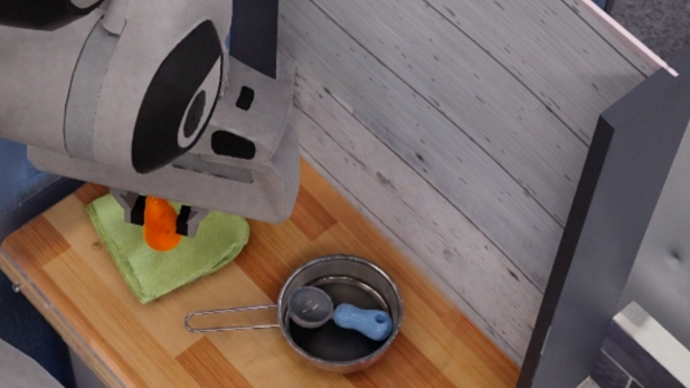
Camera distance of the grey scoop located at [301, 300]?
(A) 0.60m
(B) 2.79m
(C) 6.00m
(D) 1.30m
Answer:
D
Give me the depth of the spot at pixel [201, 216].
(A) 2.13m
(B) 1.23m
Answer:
B
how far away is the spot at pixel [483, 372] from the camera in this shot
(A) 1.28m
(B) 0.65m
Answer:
A
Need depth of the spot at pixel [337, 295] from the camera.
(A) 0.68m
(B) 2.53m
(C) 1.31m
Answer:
C
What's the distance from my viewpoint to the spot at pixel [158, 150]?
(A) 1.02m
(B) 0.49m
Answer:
A
